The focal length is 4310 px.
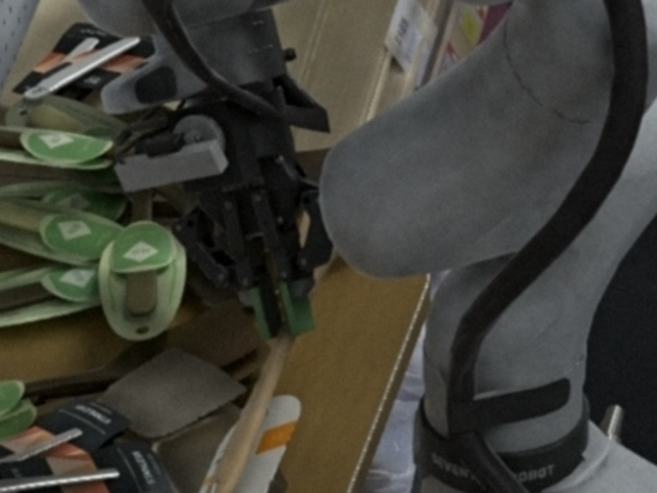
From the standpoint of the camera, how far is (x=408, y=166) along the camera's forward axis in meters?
2.822

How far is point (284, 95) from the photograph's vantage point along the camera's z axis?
10.156 feet

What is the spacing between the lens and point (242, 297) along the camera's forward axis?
121.63 inches

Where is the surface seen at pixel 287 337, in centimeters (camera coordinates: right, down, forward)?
(-2.9, 6.5, 307.6)

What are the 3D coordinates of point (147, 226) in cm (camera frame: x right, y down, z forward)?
(-14.7, -1.7, 349.6)

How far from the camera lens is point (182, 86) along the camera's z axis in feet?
9.939

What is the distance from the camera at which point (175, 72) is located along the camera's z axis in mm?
3029

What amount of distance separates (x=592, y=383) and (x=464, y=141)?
1.102m

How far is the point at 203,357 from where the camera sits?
337.4cm

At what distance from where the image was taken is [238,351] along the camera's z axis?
3.359 meters

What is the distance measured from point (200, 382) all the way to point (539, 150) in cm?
63.6

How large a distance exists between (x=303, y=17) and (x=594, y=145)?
108.6 cm

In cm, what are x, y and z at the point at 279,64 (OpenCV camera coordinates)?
(-3.5, -12.9, 305.4)

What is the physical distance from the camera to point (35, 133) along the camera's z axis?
3.565 metres

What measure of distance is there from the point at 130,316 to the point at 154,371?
2.65 inches

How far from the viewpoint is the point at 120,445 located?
10.680 feet

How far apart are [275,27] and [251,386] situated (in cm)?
44.2
